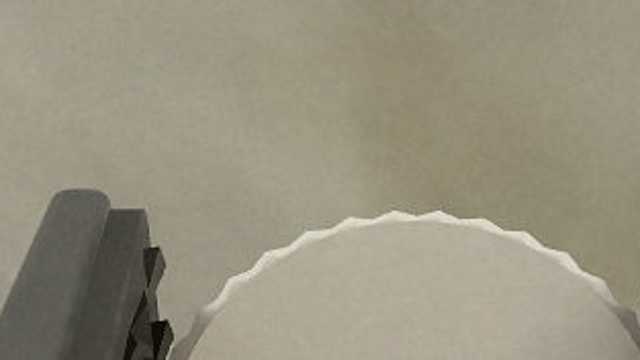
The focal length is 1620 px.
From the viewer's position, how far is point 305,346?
0.291 feet

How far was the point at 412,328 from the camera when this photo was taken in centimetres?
8.9

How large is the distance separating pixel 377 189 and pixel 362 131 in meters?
0.014

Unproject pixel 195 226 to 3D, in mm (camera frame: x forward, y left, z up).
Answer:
(241, 18, -7)

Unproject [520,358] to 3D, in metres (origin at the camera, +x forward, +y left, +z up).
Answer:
(0.088, -0.011, -0.010)

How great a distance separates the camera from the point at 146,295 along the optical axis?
93 millimetres

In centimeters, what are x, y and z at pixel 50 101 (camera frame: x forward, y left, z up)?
(22.2, 3.6, 1.1)

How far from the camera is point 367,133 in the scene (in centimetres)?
19.1

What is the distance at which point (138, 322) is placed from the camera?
8.9 cm

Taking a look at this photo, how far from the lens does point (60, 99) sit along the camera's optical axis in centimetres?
22.0

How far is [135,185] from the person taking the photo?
0.776 feet

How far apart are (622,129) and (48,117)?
92 mm

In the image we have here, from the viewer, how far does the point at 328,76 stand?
18.2 cm

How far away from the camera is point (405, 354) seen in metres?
0.088
